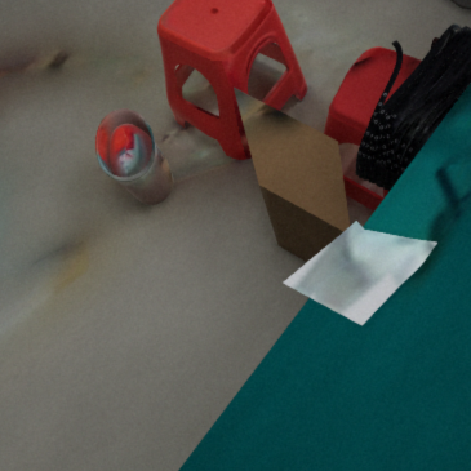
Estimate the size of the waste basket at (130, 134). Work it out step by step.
Real size ≈ 36.9 cm
Edges: (108, 113), (155, 205)
Size in pixels = √((155 - 108)² + (205 - 113)²) = 103 px
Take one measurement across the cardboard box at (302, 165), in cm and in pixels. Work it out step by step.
Real size ≈ 25.5 cm
Edges: (257, 178), (340, 156)
Size in pixels = √((340 - 257)² + (178 - 156)²) = 86 px
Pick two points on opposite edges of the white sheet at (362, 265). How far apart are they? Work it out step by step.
Real size ≈ 18.9 cm
Edges: (336, 238), (391, 294)
Size in pixels = √((391 - 336)² + (294 - 238)²) = 78 px
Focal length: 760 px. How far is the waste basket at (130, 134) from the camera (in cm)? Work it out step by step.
Depth = focal length · real size / size in pixels = 760 · 36.9 / 103 = 272.3 cm
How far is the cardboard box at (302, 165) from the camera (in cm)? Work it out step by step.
Depth = focal length · real size / size in pixels = 760 · 25.5 / 86 = 225.3 cm
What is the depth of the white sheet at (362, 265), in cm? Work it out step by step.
Depth = focal length · real size / size in pixels = 760 · 18.9 / 78 = 184.2 cm
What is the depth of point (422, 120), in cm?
195.5
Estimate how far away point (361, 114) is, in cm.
222.9
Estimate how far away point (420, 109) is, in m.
1.970
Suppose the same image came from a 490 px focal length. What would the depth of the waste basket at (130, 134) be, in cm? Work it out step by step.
Depth = focal length · real size / size in pixels = 490 · 36.9 / 103 = 175.5 cm
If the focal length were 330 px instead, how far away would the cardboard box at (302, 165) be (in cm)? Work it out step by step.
Depth = focal length · real size / size in pixels = 330 · 25.5 / 86 = 97.8 cm
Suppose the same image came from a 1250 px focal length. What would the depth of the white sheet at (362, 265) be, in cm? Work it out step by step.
Depth = focal length · real size / size in pixels = 1250 · 18.9 / 78 = 302.9 cm
